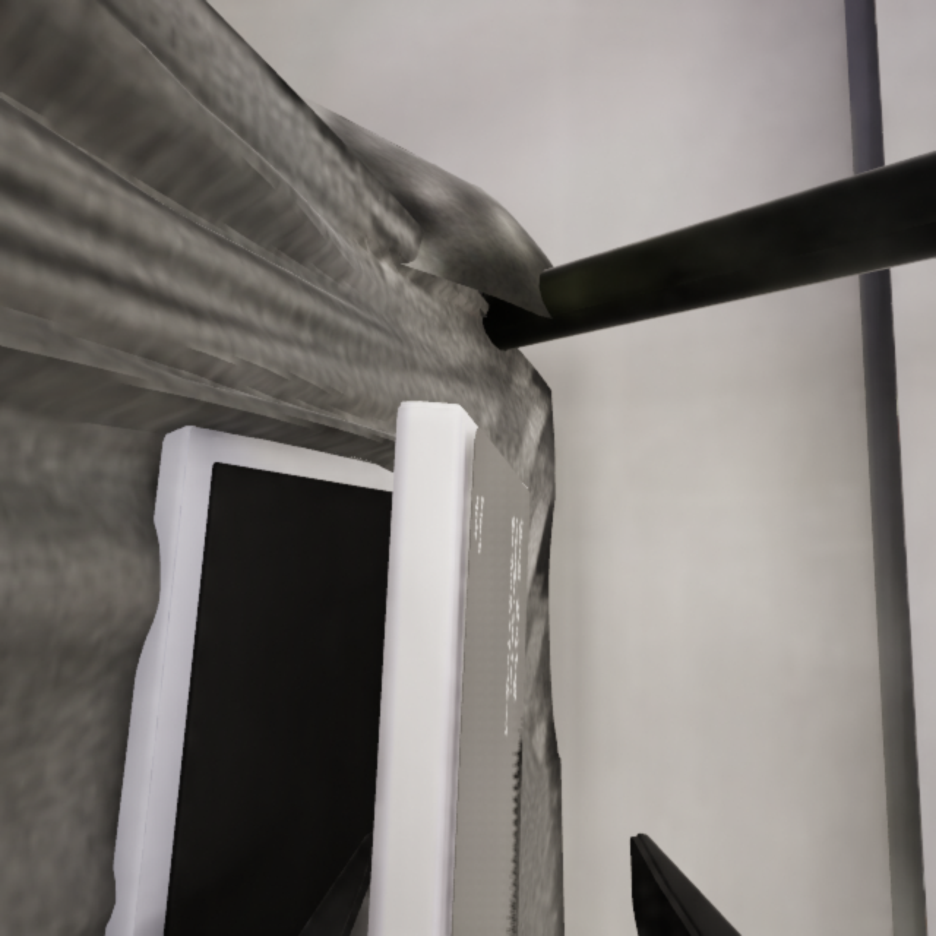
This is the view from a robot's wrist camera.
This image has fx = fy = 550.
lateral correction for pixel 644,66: right: 7.4 centimetres
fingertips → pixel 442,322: 15.2 centimetres
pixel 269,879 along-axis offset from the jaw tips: 1.2 centimetres
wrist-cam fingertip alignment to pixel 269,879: left: 4.4 centimetres and down: 0.8 centimetres
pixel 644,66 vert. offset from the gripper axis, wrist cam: up: 26.8 centimetres
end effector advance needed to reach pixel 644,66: 12.7 centimetres
